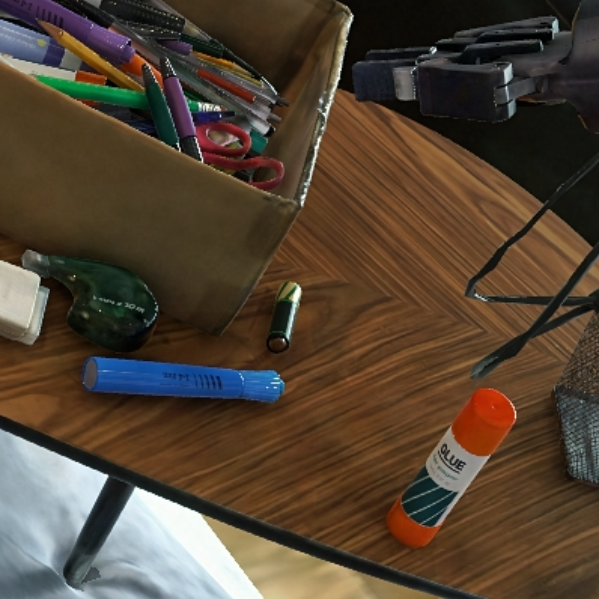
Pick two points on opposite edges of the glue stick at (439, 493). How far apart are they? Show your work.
Actual span ≈ 2.6 cm
Opposite edges: (415, 476), (454, 504)
Span in the image = sqrt((454 - 415)^2 + (504 - 476)^2) = 48 px
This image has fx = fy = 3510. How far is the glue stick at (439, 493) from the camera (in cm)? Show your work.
Depth = focal length * actual span / span in the image = 3510 * 2.6 / 48 = 190.1 cm
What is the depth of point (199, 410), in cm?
193.0
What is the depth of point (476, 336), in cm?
208.3
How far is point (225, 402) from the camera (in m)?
1.944
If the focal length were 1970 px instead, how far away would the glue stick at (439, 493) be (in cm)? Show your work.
Depth = focal length * actual span / span in the image = 1970 * 2.6 / 48 = 106.7 cm
